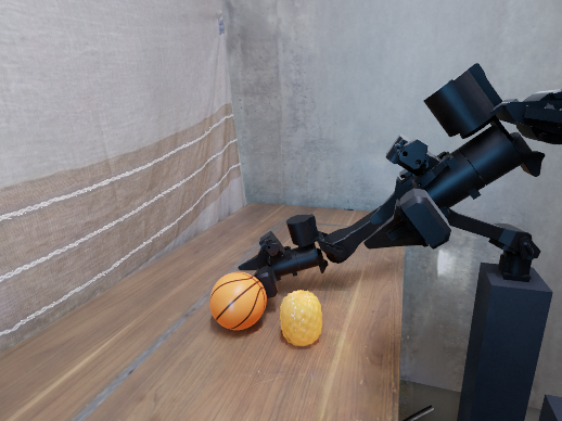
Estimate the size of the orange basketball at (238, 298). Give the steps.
True size ~ 11.2 cm
Edges: (238, 272), (238, 329)
Size in the image = 329 - 272 = 57 px
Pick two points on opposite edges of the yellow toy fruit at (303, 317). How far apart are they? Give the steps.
True size ~ 8.1 cm
Edges: (280, 317), (321, 317)
Size in the image = 321 - 280 = 41 px
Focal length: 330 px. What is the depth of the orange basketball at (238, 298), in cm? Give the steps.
Distance from the camera = focal length * true size / size in the image = 330 * 11.2 / 57 = 64.8 cm
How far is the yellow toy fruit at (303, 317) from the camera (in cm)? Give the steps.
Distance from the camera = focal length * true size / size in the image = 330 * 8.1 / 41 = 65.2 cm
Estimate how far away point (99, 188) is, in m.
0.819
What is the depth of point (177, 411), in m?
0.517
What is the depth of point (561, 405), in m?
0.524
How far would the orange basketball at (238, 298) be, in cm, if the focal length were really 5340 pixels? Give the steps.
Distance from the camera = focal length * true size / size in the image = 5340 * 11.2 / 57 = 1049.3 cm
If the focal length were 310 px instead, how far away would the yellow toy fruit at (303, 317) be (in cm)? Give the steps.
Distance from the camera = focal length * true size / size in the image = 310 * 8.1 / 41 = 61.2 cm
